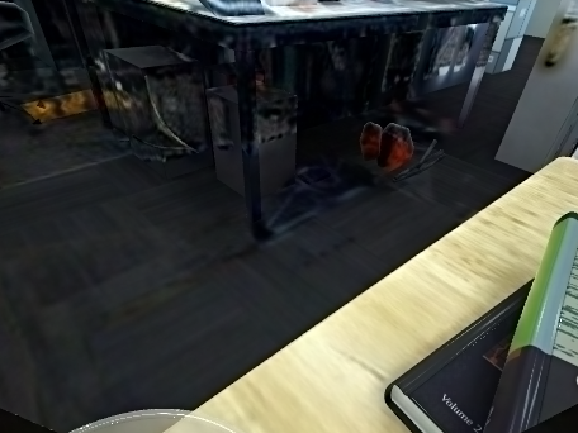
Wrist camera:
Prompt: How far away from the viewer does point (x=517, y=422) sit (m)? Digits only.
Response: 0.144

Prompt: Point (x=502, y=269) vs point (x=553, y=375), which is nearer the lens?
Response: point (x=553, y=375)

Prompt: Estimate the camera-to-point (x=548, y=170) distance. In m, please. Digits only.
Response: 0.497

